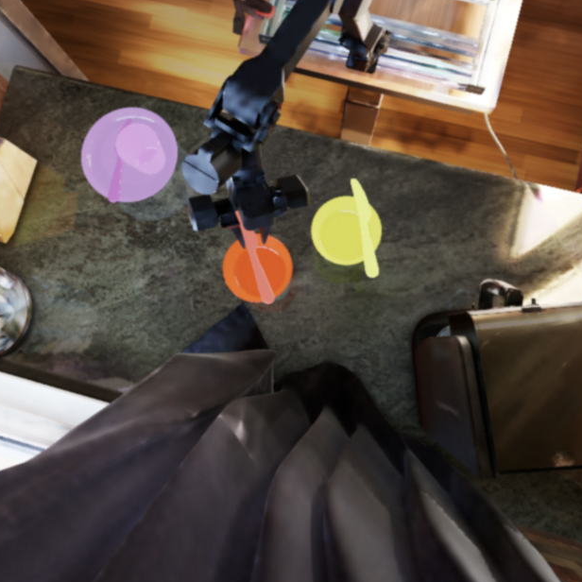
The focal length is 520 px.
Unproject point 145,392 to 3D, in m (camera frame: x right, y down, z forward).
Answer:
(-0.190, 0.133, 0.681)

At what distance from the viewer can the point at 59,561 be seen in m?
0.333

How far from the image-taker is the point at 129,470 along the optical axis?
1.593 feet

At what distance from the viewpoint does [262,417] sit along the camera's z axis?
0.784 metres

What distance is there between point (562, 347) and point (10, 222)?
99.5 centimetres

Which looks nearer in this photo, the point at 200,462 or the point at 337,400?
the point at 200,462

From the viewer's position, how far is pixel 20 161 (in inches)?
39.81

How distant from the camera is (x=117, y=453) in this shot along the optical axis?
17.25 inches

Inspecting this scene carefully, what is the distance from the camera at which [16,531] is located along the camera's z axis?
12.00 inches

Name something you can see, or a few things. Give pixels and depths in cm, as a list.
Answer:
- purple knife (113,196): 97.2 cm
- yellow plastic table knife (367,240): 87.9 cm
- purple cup (144,159): 100.4 cm

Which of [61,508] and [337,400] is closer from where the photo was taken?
[61,508]

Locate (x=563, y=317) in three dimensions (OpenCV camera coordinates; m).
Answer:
(0.342, 0.034, 0.653)

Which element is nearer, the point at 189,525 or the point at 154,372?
the point at 189,525

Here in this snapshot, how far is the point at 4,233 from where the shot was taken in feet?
3.354

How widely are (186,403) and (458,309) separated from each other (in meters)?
0.574

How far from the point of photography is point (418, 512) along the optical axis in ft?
1.866

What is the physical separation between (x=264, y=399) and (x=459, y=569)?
0.489 meters

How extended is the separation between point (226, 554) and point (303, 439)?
29.8cm
